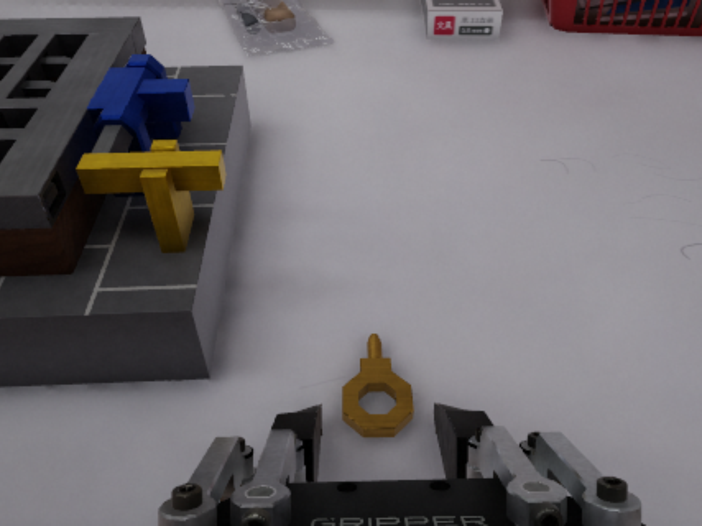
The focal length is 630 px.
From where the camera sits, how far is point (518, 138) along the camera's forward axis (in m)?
0.374

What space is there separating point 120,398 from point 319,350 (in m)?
0.078

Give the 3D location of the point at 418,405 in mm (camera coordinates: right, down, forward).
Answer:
(25, 54, 236)

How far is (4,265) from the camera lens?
0.228 meters

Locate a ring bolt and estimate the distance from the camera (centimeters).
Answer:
(397,387), 23.4 centimeters

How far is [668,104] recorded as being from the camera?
0.403m

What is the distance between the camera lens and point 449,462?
0.184 meters

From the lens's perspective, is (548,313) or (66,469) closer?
(66,469)

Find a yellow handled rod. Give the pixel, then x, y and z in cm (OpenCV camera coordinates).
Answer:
[99,178], at (-9.0, -3.0, 22.5)

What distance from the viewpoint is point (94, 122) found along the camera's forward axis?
0.837 feet

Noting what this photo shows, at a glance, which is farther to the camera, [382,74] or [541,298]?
[382,74]

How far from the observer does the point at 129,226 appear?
9.97 inches

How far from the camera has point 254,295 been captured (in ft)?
0.920

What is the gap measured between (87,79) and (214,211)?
7.9 centimetres

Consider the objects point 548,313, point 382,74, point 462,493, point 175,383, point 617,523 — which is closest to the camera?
point 617,523

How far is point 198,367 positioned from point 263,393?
1.06 inches

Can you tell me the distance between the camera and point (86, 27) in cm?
31.1

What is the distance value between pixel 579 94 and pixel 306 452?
33.7cm

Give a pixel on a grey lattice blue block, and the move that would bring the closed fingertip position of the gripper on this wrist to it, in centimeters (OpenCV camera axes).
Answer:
(40, 125), offset (-12.8, -10.6, 1.1)

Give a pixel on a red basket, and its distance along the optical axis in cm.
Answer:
(559, 18), 48.2 cm

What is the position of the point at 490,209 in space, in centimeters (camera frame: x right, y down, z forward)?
(7.3, -2.8, 32.4)
